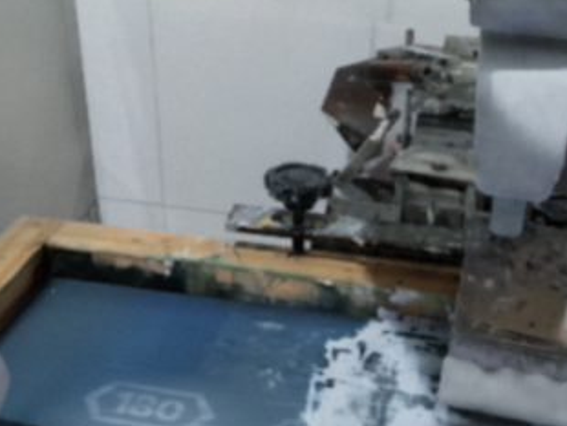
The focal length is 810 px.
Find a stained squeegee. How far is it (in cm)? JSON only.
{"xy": [533, 280], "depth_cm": 49.6}
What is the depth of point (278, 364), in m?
0.51
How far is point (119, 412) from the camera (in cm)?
46.8
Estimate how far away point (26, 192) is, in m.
1.09
